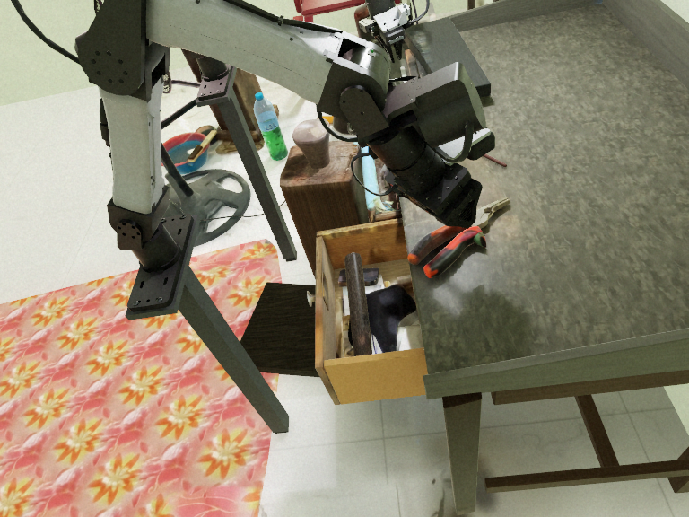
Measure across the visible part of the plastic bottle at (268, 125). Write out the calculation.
Real size ≈ 26.5 cm
Opposite edges: (260, 100), (280, 159)
Size in the image = √((280 − 260)² + (159 − 100)²) = 62 px
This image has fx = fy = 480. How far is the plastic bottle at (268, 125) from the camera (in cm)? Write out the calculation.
Depth = focal length × real size / size in the image = 480 × 26.5 / 62 = 205.2 cm
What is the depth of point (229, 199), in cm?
198.1
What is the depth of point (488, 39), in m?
1.124
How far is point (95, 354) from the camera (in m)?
1.603
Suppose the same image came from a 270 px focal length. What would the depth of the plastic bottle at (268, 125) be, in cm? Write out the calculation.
Depth = focal length × real size / size in the image = 270 × 26.5 / 62 = 115.4 cm
